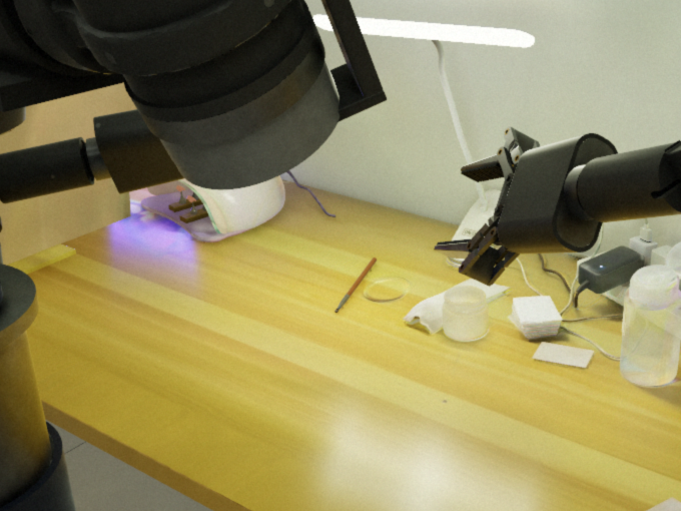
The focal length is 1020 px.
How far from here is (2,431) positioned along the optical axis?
83.3 centimetres

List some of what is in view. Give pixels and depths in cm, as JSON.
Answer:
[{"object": "frosted jar", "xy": [459, 317], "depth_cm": 111.4}]

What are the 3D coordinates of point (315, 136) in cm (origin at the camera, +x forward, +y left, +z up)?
(50.1, 1.2, 5.8)

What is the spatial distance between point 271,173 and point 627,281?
2.481 ft

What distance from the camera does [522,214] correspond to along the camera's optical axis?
2.579 ft

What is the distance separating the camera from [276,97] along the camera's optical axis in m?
0.474

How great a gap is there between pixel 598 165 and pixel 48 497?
0.537m

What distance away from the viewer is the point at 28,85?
53.3 cm

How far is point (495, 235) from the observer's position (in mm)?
825

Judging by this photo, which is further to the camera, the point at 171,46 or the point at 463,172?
the point at 463,172

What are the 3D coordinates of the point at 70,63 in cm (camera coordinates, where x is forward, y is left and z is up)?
(51.5, 13.4, 9.6)

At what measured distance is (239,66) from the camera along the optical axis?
460 mm

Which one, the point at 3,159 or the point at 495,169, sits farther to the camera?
the point at 3,159

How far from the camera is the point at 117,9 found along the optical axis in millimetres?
436

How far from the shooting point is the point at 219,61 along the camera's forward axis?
455mm

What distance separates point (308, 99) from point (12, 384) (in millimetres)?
462

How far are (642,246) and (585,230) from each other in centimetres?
44.1

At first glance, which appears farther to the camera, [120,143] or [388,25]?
[388,25]
